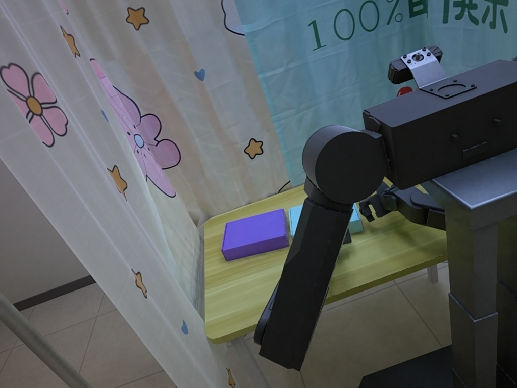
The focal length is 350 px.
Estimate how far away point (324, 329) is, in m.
1.728
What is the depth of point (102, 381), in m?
1.892
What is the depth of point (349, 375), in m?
1.504
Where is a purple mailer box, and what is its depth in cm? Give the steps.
Position in the image: (261, 232)
Edge pixels: (222, 242), (288, 226)
Size in the image = sqrt((288 - 222)^2 + (242 - 226)^2) = 68 px
True size: about 23.4 cm
Distance from the camera = focal length * true size / size in the image = 350 * 23.4 / 68 = 120.4 cm
